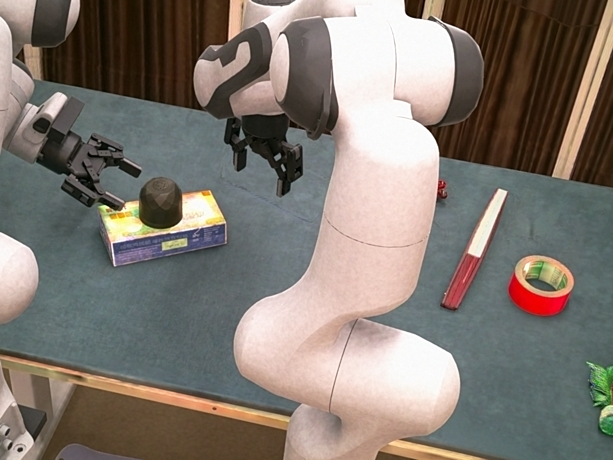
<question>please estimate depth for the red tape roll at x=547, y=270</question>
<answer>about 1.74 metres</answer>
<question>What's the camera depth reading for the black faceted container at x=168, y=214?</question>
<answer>about 1.67 metres</answer>
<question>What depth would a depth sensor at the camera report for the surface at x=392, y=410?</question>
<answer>about 1.05 metres</answer>
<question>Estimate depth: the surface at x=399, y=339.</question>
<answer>about 1.07 metres</answer>
